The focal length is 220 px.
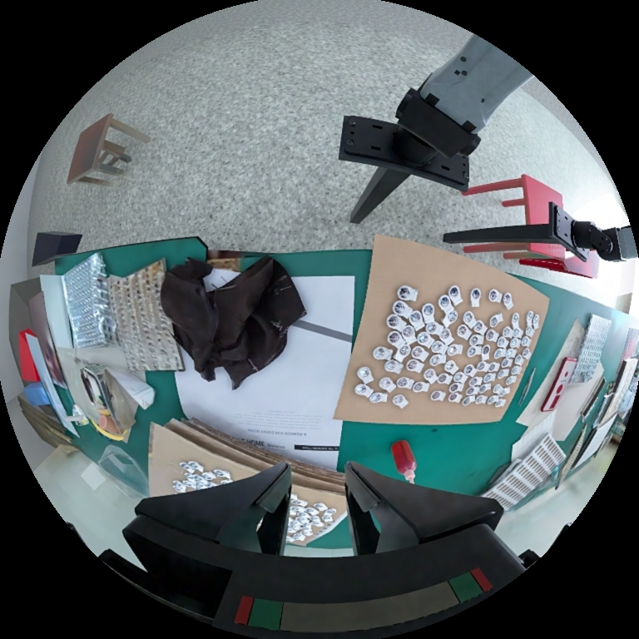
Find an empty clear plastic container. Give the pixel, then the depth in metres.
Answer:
(135, 480), 0.445 metres

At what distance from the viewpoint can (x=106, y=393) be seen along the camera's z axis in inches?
13.44

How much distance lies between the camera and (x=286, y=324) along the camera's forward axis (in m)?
0.316

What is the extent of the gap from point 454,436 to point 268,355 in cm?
44.2

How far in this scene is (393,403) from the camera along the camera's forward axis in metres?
0.363

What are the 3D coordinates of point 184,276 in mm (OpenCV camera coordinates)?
(-202, -64, 288)

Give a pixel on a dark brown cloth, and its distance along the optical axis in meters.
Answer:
(238, 340), 0.328 meters

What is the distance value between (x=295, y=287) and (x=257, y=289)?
0.053 metres

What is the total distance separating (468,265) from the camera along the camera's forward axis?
0.941 ft

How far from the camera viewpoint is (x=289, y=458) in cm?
39.8

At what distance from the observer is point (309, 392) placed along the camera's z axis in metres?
0.360

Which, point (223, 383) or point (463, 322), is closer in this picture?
point (463, 322)

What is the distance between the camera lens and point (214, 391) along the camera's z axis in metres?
0.363

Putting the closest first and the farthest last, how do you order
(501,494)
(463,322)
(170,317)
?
(170,317) → (463,322) → (501,494)

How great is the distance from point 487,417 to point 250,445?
1.703 ft

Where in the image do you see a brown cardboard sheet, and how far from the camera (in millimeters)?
(423, 277), 296 millimeters

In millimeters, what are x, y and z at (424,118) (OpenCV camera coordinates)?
(96, -184, 130)

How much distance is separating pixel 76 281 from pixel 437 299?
762 mm

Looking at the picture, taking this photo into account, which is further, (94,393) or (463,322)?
(94,393)

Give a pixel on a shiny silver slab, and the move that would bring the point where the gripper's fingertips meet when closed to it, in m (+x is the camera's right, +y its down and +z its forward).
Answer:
(91, 324), offset (-0.533, -0.065, 0.236)

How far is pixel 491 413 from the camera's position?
1.211ft
